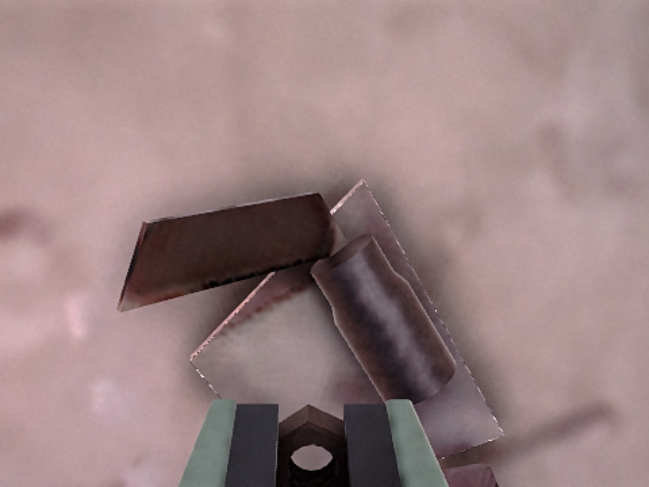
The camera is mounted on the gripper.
1. Camera-to-pixel <365, 476> range (cm)?
13.0 cm
2. what is distance of the steel socket at <367, 314> to the camera
[cm]
19.3 cm
3. Under 40 cm from the camera, pixel <361, 260>?
yes
